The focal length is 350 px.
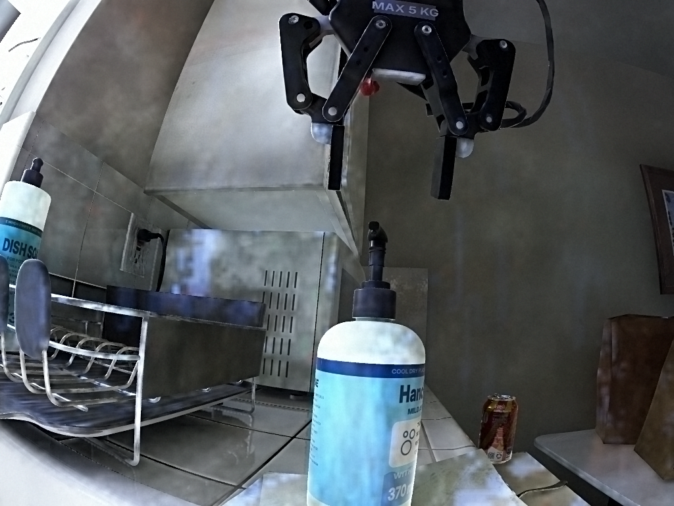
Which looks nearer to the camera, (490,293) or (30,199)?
(30,199)

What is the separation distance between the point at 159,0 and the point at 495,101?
78.3 centimetres

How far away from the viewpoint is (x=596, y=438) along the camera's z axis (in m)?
0.782

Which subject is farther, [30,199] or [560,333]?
[560,333]

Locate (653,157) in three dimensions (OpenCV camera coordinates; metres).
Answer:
(1.443, -0.433, 1.087)

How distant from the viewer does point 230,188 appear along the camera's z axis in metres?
0.594

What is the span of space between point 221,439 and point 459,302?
3.096 feet

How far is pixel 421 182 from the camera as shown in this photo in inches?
48.09

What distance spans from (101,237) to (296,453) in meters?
0.489

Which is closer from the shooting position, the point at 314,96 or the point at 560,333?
the point at 314,96

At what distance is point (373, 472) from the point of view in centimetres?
16.3

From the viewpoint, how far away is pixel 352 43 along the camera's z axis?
0.559 ft

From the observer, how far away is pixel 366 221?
1216 millimetres

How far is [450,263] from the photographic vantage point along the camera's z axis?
1134mm

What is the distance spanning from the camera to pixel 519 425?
95.8cm

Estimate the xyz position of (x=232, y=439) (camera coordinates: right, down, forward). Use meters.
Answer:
(-0.109, 0.193, 0.317)

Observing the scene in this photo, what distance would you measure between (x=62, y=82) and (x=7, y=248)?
320mm
